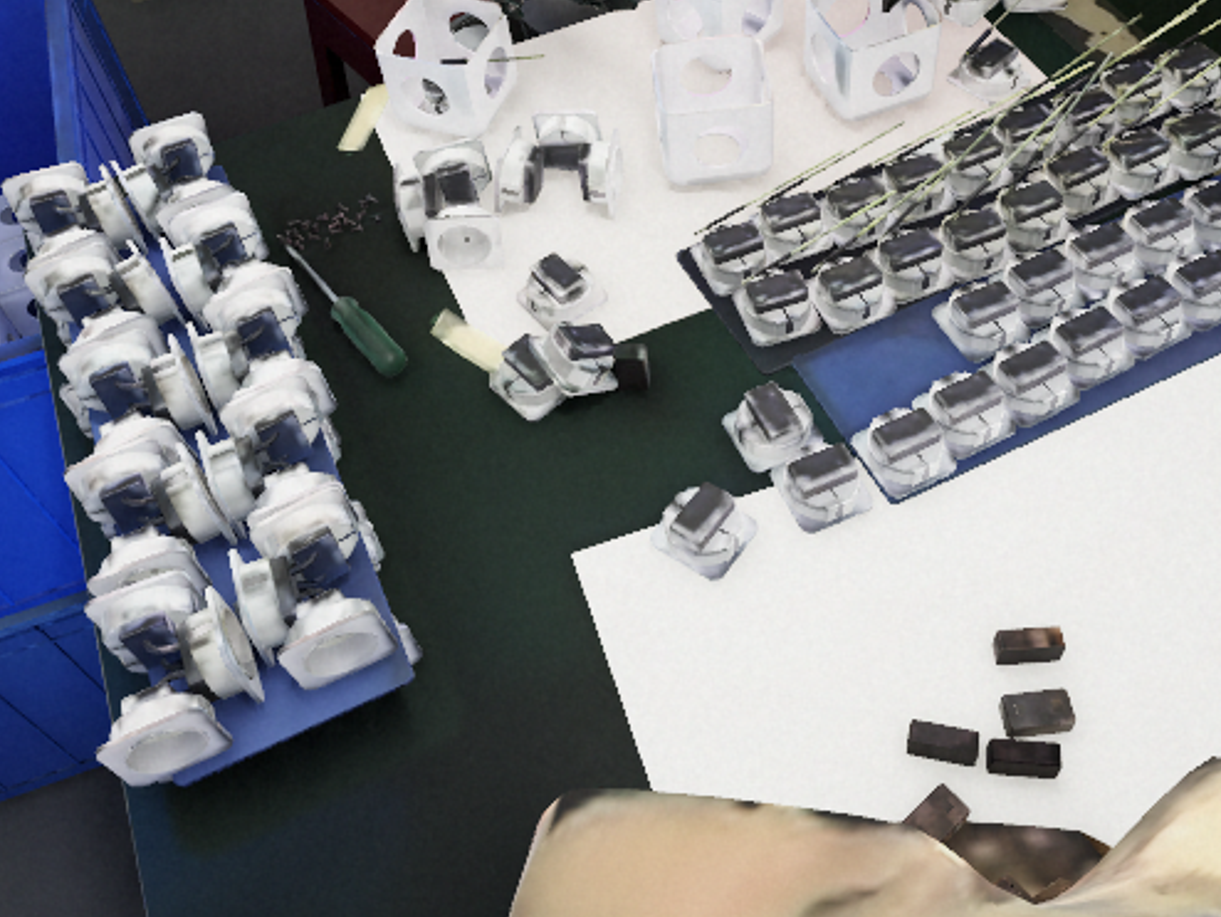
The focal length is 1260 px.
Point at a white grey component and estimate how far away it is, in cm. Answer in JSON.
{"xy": [1217, 270], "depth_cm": 80.9}
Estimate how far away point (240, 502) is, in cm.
68.6
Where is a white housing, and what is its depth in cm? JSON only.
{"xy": [752, 114], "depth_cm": 87.5}
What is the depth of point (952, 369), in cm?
80.8
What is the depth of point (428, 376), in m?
0.839
